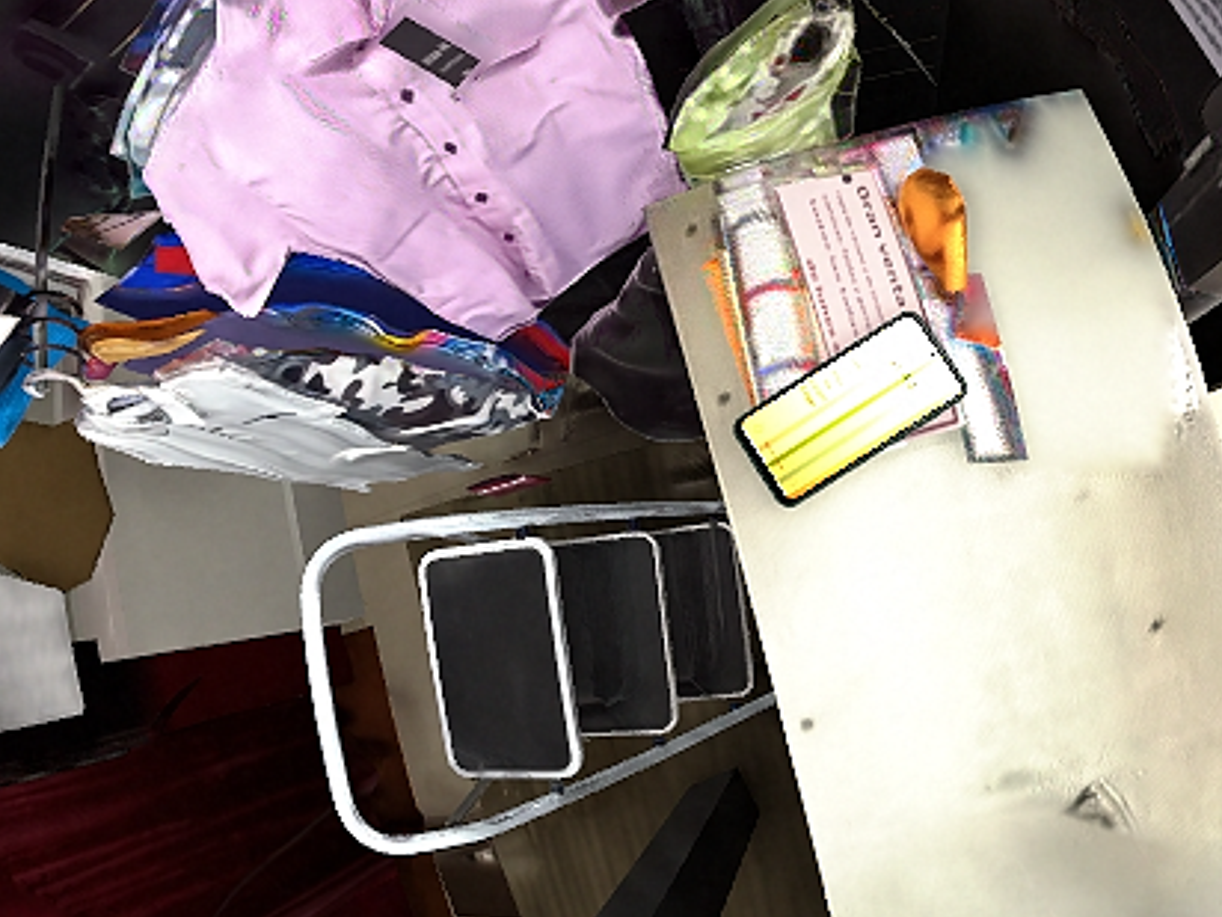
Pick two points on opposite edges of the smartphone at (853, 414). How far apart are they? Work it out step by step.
Actual span ≈ 8.0 cm
Endpoints: (821, 364), (878, 453)
Span in the image = √((878 − 821)² + (453 − 364)²) = 106 px
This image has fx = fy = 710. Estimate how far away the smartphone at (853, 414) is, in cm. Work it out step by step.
Depth = focal length × actual span / span in the image = 710 × 8.0 / 106 = 53.6 cm
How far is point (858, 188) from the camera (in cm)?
50.9
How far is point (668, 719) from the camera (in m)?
1.21
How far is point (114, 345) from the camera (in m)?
0.56
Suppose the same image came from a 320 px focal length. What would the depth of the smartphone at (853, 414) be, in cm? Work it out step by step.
Depth = focal length × actual span / span in the image = 320 × 8.0 / 106 = 24.2 cm
